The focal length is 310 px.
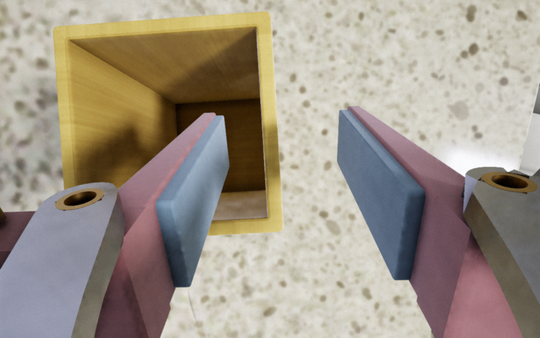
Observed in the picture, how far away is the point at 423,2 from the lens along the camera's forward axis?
254 millimetres

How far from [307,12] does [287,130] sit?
0.324 ft

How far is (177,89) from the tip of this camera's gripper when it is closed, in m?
0.12

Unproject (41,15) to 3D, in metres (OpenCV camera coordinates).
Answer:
(-0.193, -0.129, 0.260)

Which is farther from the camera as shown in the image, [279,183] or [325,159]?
[325,159]

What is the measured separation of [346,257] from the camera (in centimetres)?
25.9

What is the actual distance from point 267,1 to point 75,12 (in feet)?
0.53

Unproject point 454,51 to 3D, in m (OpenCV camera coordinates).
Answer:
(0.152, -0.096, 0.254)

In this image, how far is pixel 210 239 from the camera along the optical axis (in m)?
0.26

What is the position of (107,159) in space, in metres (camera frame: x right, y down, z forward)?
(-0.076, -0.005, 0.145)

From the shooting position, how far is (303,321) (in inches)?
10.26

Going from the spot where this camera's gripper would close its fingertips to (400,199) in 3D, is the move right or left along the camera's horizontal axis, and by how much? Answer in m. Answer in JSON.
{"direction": "right", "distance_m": 0.019}

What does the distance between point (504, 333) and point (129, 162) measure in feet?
0.55

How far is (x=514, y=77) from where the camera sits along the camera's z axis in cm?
25.4

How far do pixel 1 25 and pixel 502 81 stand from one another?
42.1 centimetres

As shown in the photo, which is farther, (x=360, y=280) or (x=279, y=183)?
(x=360, y=280)

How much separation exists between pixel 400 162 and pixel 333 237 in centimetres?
20.8

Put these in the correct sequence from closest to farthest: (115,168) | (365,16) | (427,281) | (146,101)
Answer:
(427,281) < (115,168) < (146,101) < (365,16)

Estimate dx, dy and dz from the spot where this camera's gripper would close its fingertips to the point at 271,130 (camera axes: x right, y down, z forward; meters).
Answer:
(-0.004, -0.004, 0.011)

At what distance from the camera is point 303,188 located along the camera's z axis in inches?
10.18

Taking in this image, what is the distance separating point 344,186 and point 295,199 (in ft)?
0.14

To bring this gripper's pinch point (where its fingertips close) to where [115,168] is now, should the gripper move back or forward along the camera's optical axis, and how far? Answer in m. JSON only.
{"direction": "forward", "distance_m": 0.042}

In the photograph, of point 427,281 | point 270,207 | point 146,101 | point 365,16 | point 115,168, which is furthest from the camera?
point 365,16

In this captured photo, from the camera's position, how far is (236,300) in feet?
0.86

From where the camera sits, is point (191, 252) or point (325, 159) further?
point (325, 159)

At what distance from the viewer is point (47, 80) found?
0.26 m

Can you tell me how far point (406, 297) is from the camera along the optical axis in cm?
25.8
